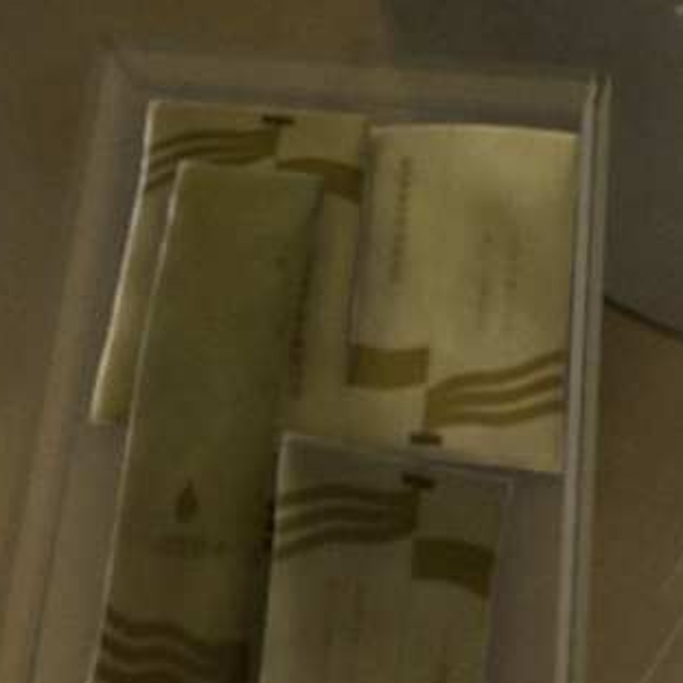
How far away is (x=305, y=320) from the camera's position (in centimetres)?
33.5

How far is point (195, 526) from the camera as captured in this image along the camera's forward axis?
1.031ft

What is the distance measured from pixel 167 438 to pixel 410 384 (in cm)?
7.0

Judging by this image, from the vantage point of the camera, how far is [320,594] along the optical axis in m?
0.309

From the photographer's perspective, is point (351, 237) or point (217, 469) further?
point (351, 237)

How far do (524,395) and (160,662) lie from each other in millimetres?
121

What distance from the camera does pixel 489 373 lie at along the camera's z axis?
1.074ft

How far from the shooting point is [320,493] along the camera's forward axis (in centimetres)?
31.4

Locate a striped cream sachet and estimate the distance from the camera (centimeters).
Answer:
(482, 342), 32.9 centimeters

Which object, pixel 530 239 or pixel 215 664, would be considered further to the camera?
pixel 530 239

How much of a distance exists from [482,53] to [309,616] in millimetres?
256

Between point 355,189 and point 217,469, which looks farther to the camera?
point 355,189

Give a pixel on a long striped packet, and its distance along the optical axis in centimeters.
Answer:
(202, 331), 32.2 centimeters

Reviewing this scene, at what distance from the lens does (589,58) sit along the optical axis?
1.645 feet

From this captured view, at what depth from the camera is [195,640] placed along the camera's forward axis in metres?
0.309

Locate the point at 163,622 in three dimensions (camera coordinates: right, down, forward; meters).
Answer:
(-0.046, 0.073, 0.311)

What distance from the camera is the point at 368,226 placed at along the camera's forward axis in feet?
1.121

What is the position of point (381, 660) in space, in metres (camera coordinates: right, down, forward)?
(0.011, 0.083, 0.309)

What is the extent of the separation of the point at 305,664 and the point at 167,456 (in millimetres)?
66
